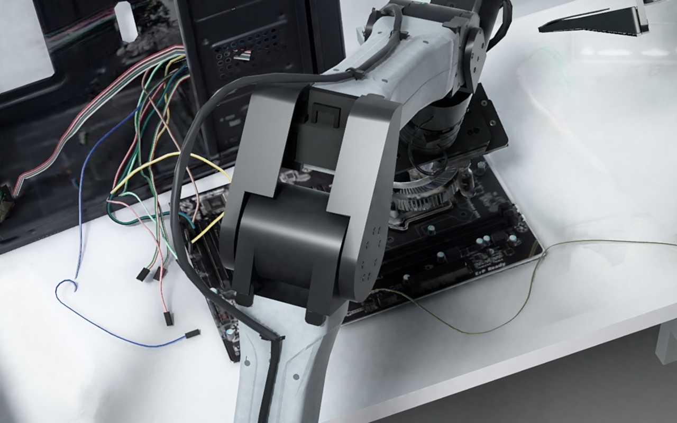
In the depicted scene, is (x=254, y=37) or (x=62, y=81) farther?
(x=62, y=81)

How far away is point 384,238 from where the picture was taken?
847 mm

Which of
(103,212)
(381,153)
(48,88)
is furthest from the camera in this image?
(48,88)

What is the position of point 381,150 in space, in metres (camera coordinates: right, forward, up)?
(0.026, 0.795, 0.037)

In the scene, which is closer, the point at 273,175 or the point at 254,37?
the point at 273,175

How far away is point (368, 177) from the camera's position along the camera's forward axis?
796mm

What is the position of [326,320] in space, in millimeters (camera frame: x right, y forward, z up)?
(-8, 823, -67)

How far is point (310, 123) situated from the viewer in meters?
0.835

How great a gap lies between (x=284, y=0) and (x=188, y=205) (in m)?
0.225

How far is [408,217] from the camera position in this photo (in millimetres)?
1268

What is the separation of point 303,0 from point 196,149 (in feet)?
0.693

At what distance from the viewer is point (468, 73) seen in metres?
1.011

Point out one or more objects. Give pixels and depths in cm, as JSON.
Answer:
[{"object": "pink wire", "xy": [170, 322], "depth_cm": 121.3}]

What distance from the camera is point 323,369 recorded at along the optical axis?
868 millimetres

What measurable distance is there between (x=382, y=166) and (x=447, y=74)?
18.8 centimetres

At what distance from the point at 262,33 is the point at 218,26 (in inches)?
1.90

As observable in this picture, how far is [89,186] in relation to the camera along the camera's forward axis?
1337 millimetres

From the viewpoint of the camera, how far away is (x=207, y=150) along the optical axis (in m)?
1.324
